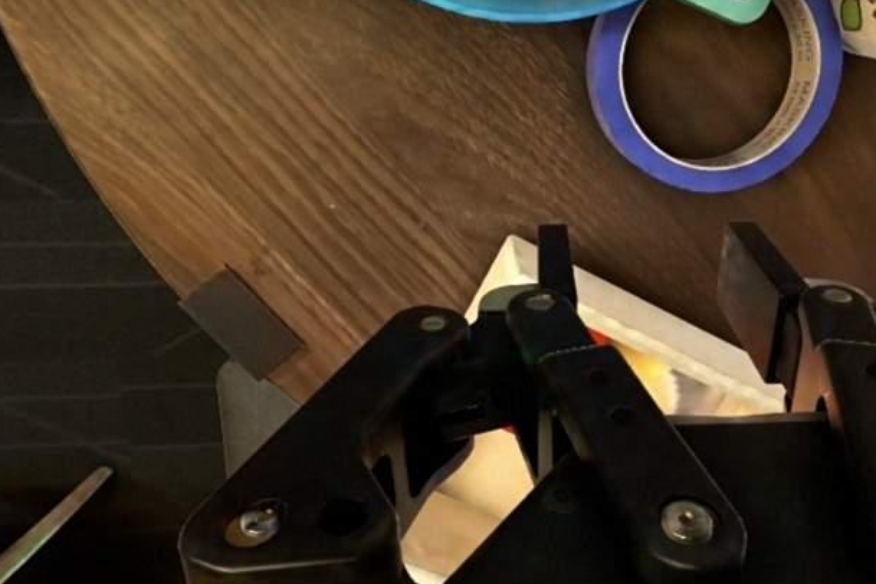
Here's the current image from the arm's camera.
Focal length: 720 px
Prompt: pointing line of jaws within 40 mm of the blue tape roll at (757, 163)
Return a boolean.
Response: false

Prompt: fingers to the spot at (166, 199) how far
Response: 214 mm

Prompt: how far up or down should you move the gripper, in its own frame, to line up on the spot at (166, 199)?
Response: down 29 mm

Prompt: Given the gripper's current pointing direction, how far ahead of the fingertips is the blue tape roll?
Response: 117 mm

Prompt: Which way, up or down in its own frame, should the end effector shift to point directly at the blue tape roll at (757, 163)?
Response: down

